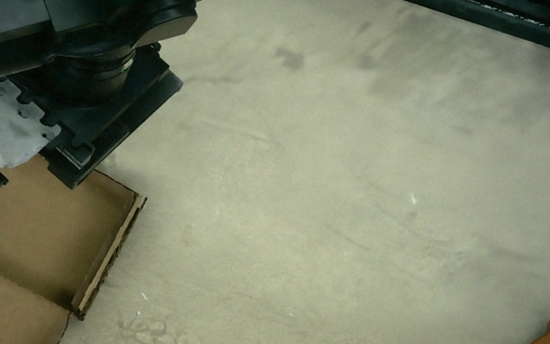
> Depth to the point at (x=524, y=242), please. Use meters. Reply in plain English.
The distance from the camera to the point at (x=524, y=242) is 1.24m.
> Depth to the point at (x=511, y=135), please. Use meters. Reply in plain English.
The distance from the camera to the point at (x=511, y=135) is 1.25m.
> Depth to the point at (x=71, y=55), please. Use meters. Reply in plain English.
The distance from the camera to the point at (x=71, y=55) is 0.88m.
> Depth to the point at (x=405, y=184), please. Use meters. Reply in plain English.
The distance from the camera to the point at (x=405, y=184) is 1.23m.
